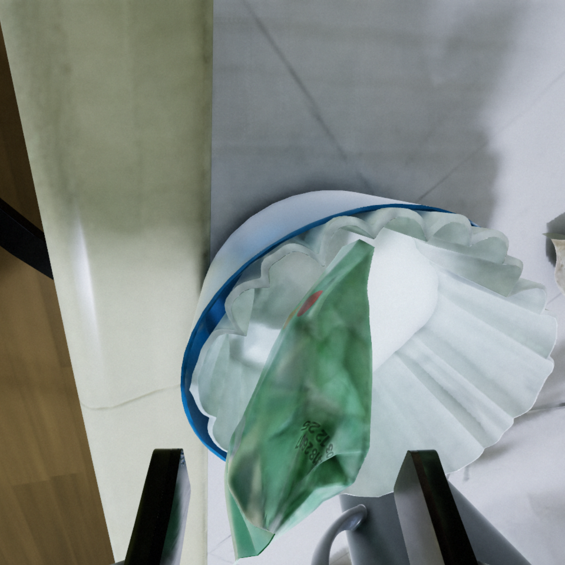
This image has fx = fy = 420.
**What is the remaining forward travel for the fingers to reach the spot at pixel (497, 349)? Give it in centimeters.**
4.8

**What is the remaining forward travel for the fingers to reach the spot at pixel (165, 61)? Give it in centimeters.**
7.7

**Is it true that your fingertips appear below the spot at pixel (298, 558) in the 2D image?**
no

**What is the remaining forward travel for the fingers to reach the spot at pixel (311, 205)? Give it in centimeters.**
5.7

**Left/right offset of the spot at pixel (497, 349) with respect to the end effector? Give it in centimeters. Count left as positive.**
-8.0

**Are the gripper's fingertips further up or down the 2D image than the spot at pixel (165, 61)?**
down

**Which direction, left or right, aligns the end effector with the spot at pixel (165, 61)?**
left

